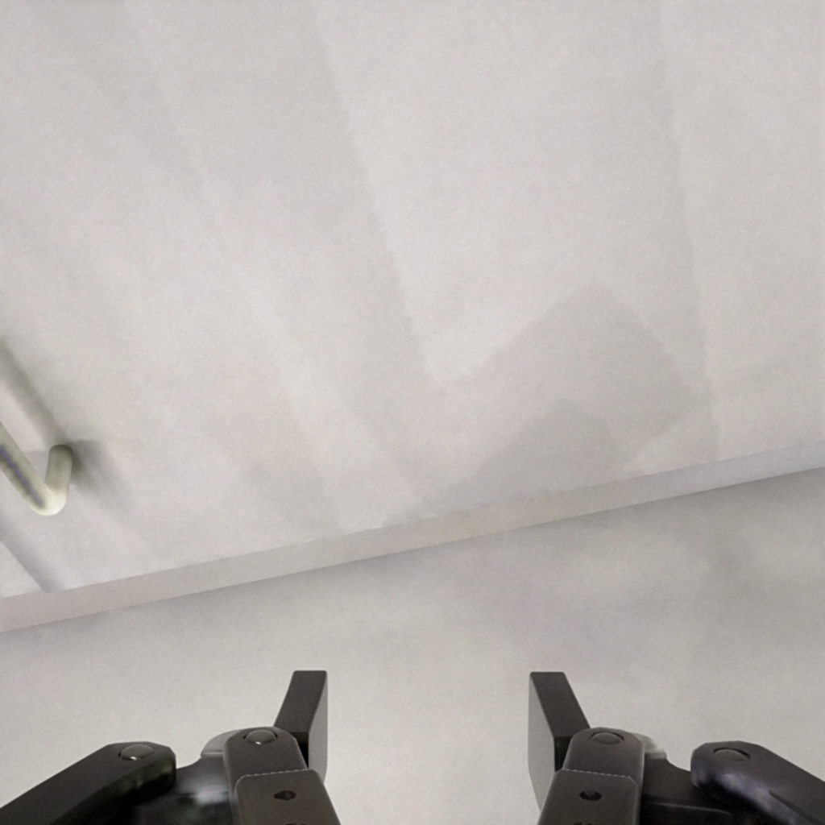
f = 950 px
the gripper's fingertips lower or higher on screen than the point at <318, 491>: lower
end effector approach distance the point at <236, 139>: 4.2 cm
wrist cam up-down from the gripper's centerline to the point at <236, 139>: up: 13.1 cm
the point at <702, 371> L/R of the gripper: right
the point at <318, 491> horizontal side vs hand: left
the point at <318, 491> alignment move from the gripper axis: left: 3.8 cm, then up: 3.0 cm
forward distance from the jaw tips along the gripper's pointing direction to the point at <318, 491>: 14.6 cm
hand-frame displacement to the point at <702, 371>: right: 9.6 cm, then up: 7.3 cm, then forward: 12.9 cm
